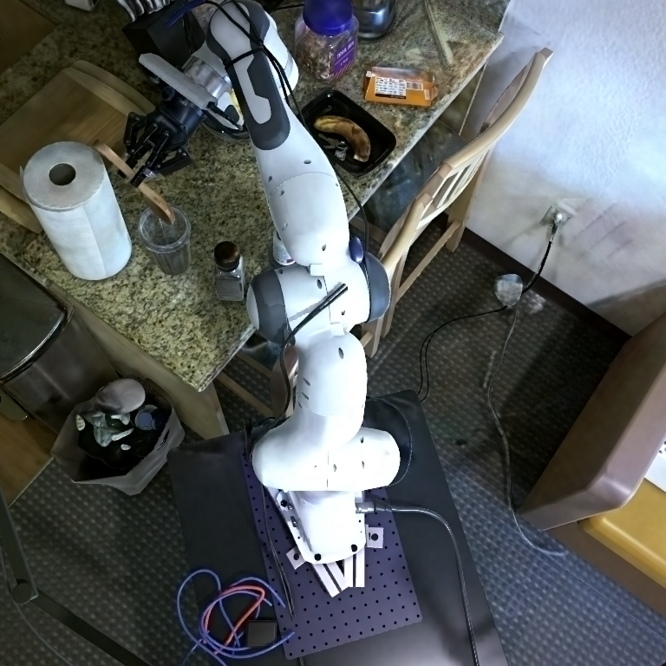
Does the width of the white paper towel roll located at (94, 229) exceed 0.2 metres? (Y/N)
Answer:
N
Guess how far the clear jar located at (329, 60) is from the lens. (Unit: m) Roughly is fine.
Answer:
1.7
